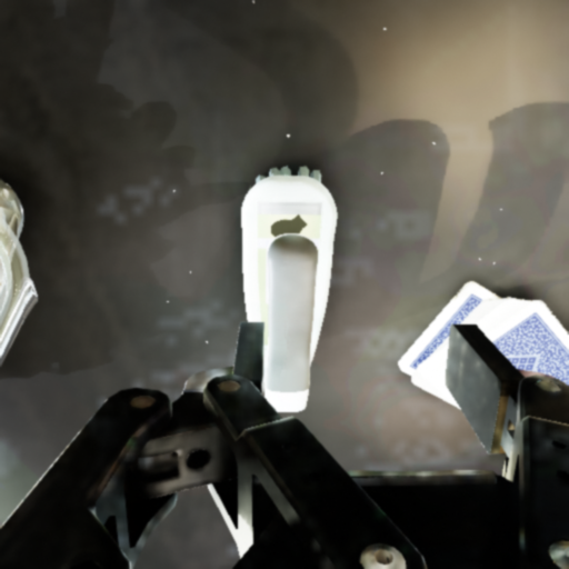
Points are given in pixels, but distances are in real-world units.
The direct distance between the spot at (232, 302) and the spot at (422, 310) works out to 101 mm.
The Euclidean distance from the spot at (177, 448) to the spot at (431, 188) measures 184 mm.
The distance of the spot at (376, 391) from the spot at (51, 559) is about 249 mm.
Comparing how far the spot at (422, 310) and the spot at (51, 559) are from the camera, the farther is the spot at (422, 310).
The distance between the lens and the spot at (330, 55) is 221 mm.
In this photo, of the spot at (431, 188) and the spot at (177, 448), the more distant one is the spot at (431, 188).
